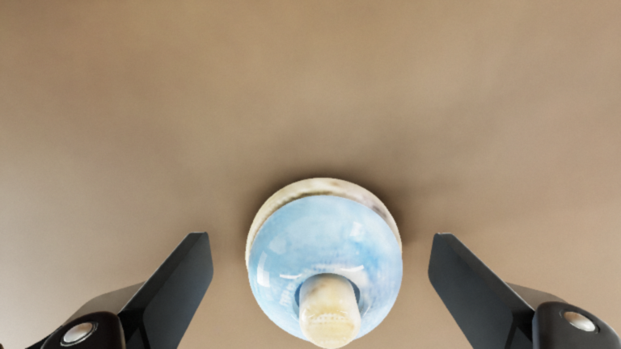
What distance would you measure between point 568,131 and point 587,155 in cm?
1.5

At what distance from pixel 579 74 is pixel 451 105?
48 millimetres

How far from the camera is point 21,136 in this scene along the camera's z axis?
0.098m

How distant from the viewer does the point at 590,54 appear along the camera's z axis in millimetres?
89

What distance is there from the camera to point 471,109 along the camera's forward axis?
95mm

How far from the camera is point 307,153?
0.100 metres

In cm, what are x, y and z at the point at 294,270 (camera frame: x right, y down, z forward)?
(-0.5, 3.1, 7.6)

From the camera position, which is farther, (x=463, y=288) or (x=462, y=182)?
(x=462, y=182)

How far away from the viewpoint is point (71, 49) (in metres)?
0.089

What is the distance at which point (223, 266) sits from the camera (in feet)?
0.377

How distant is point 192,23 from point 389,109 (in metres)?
0.080

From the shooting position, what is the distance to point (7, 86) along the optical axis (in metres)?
0.093

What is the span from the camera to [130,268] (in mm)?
115

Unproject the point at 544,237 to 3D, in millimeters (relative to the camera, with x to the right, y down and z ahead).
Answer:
(108, 29, 110)

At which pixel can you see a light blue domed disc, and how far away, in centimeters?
[328, 252], 7.5 centimeters

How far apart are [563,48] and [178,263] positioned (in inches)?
5.99

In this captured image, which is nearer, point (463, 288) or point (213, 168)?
point (463, 288)
